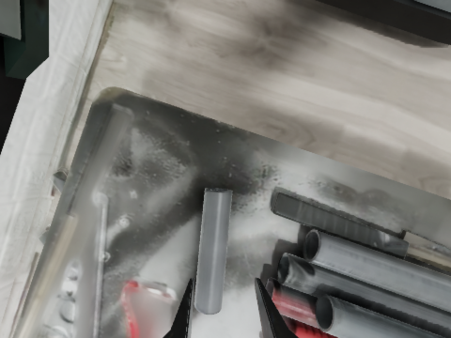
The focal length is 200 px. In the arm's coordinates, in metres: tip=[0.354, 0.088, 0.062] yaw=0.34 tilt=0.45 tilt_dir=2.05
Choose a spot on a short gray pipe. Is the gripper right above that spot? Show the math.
Short gray pipe: at (219, 235)
Going straight down, the gripper lands at: (224, 250)
Gap right in the image ~ -0.004 m
Gap up in the image ~ 0.012 m
Image right, in the arm's axes = (cos(yaw), sin(yaw)) = (cos(0.34), sin(0.34)) = (0.943, 0.333)
Image up, in the arm's axes = (-sin(yaw), cos(yaw)) = (-0.333, 0.943)
Move = gap right * image right + gap up * image up = -0.004 * (0.943, 0.333) + 0.012 * (-0.333, 0.943) = (-0.008, 0.010) m
Target = tip + move = (0.354, 0.088) + (-0.008, 0.010) = (0.346, 0.098) m
Distance to move = sqrt((-0.008)**2 + 0.010**2) = 0.013 m
Lined up (within 0.02 m)? 0.013 < 0.02, so yes
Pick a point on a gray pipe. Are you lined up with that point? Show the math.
Gray pipe: at (372, 269)
Going straight down, the gripper lands at: (224, 250)
Gap right in the image ~ 0.101 m
Gap up in the image ~ -0.008 m
Image right, in the arm's axes = (cos(yaw), sin(yaw)) = (cos(0.34), sin(0.34)) = (0.943, 0.333)
Image up, in the arm's axes = (-sin(yaw), cos(yaw)) = (-0.333, 0.943)
Move = gap right * image right + gap up * image up = 0.101 * (0.943, 0.333) + (-0.008) * (-0.333, 0.943) = (0.098, 0.026) m
Target = tip + move = (0.354, 0.088) + (0.098, 0.026) = (0.452, 0.114) m
Distance to move = sqrt(0.098**2 + 0.026**2) = 0.101 m
Lined up (within 0.02 m)? 0.101 >= 0.02, so no
